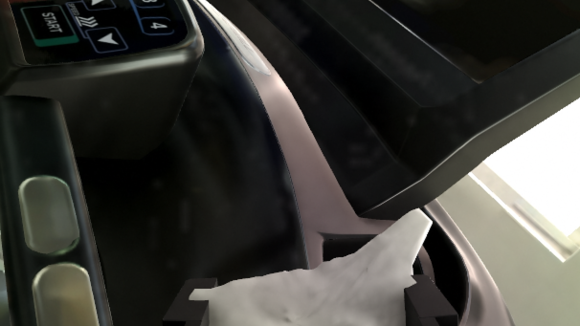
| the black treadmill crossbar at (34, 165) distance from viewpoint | 0.254 m |
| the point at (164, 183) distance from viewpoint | 0.362 m |
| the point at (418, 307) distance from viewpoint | 0.094 m |
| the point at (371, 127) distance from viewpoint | 0.490 m |
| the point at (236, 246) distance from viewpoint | 0.337 m |
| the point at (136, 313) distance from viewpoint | 0.307 m |
